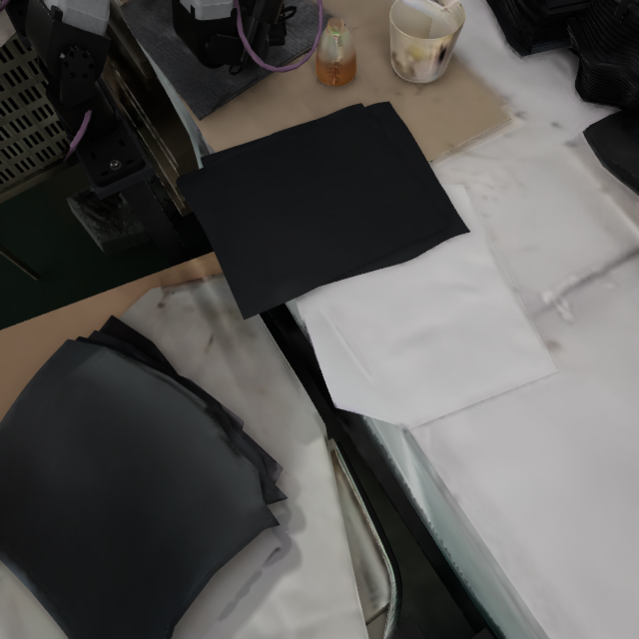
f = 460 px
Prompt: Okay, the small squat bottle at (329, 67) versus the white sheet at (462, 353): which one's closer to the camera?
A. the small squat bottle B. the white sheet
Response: B

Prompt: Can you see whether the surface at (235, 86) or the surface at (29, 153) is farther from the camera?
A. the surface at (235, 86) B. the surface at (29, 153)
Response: B

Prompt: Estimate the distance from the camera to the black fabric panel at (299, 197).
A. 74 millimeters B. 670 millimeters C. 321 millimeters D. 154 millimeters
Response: B

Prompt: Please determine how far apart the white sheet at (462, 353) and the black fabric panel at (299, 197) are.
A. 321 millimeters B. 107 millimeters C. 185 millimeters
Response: A

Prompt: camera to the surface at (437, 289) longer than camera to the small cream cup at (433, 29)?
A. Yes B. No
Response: B

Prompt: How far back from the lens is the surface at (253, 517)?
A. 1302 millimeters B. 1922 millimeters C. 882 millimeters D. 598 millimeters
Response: D

